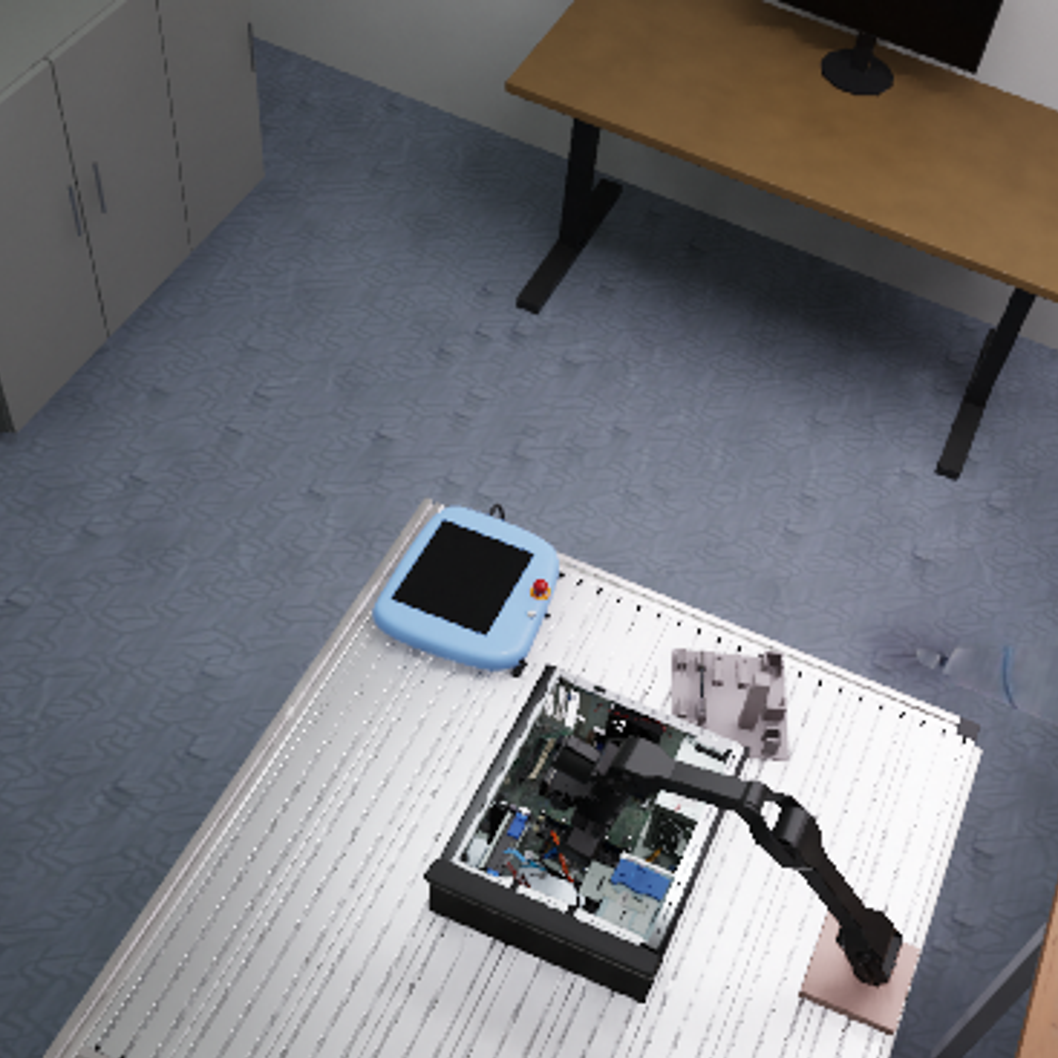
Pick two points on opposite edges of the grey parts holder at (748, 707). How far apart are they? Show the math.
Real size ≈ 21.1 cm
Edges: (672, 704), (787, 704)
Size in the image = 787 − 672 = 115 px
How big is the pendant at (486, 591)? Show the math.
Real size ≈ 27.9 cm
Edges: (406, 552), (541, 619)
Size in the image = √((541 − 406)² + (619 − 552)²) = 151 px
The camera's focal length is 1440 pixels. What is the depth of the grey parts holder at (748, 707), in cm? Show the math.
Depth = focal length × real size / size in the image = 1440 × 21.1 / 115 = 264.2 cm
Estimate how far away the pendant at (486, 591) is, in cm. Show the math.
Depth = focal length × real size / size in the image = 1440 × 27.9 / 151 = 266.1 cm
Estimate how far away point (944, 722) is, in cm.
261.4
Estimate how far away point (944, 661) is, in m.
3.690
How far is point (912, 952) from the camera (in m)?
2.317
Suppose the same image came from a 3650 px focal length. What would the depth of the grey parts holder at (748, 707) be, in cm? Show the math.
Depth = focal length × real size / size in the image = 3650 × 21.1 / 115 = 669.7 cm
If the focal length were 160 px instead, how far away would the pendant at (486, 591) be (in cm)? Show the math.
Depth = focal length × real size / size in the image = 160 × 27.9 / 151 = 29.6 cm
